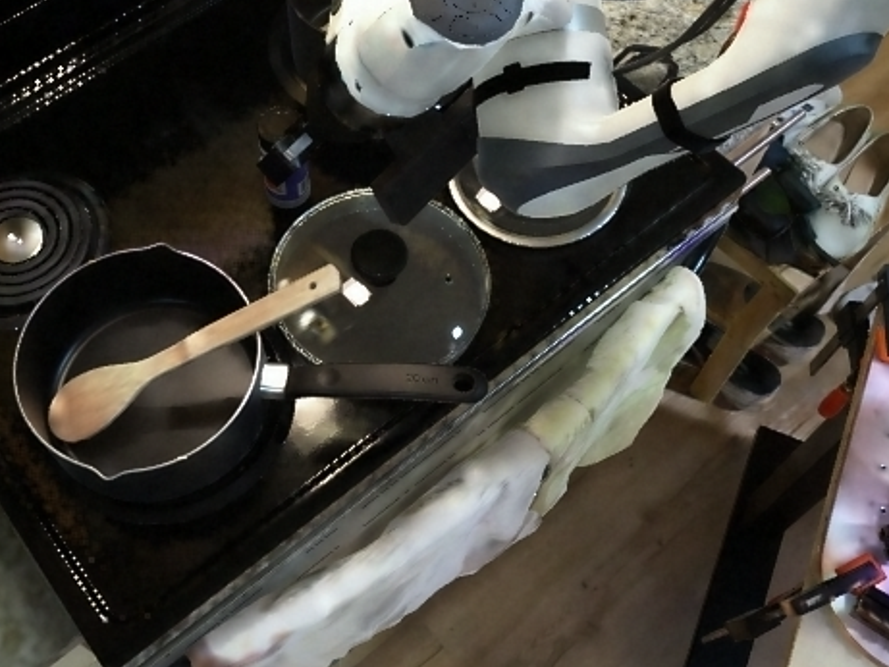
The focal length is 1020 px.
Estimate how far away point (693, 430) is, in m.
1.841
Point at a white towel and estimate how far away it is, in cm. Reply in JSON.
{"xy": [286, 625], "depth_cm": 89.3}
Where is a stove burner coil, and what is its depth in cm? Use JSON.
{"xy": [22, 236], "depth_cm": 102.4}
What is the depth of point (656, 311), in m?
1.022
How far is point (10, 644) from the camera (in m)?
0.895
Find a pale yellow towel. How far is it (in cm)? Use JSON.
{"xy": [621, 382], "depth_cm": 101.0}
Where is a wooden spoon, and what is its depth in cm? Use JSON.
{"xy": [76, 417], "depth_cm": 89.5}
